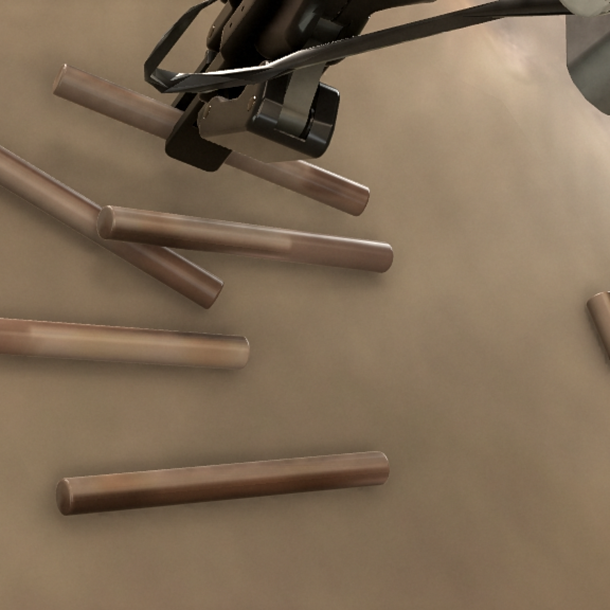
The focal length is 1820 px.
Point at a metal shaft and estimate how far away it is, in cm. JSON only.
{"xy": [150, 109], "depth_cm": 65.7}
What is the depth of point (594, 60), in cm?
53.7
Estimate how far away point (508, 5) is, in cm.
54.2
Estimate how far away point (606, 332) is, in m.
0.731
